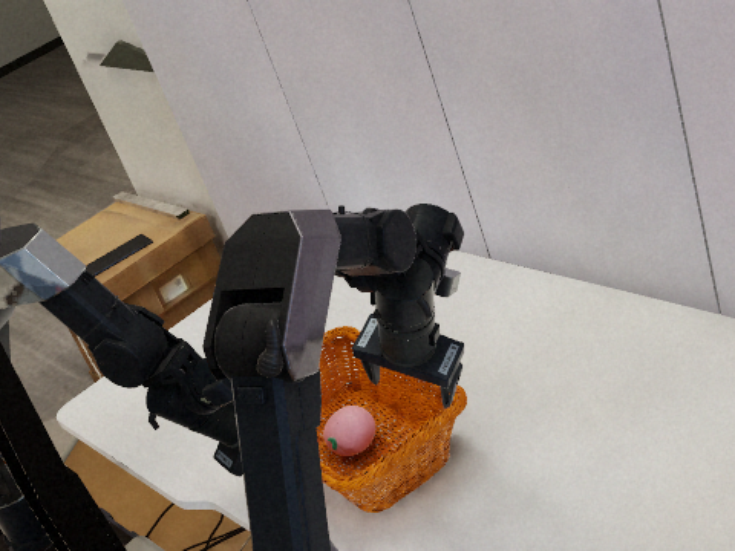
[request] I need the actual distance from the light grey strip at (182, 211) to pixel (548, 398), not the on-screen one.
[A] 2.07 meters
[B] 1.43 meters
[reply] B
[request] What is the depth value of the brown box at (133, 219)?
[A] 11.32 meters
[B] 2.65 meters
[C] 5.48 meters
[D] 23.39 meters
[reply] B
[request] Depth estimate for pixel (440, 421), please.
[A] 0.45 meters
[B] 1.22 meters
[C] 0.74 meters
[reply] B
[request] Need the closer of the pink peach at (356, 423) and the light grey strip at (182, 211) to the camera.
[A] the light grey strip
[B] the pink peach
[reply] B
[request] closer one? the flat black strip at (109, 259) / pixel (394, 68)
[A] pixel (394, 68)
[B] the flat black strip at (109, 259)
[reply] A
